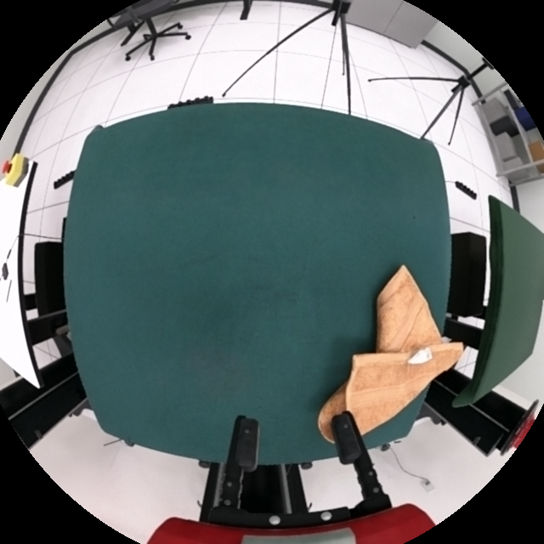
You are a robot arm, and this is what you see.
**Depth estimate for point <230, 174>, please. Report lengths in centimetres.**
Looks like 27.3 centimetres.

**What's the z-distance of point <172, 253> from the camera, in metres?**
Roughly 0.274 metres.

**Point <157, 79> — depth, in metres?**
Estimated at 0.890 metres.

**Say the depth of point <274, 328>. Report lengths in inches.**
Somewhere near 11.3 inches.

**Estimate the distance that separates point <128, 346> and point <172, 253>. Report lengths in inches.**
It comes to 7.0 inches.

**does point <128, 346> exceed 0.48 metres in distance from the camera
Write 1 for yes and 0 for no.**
0

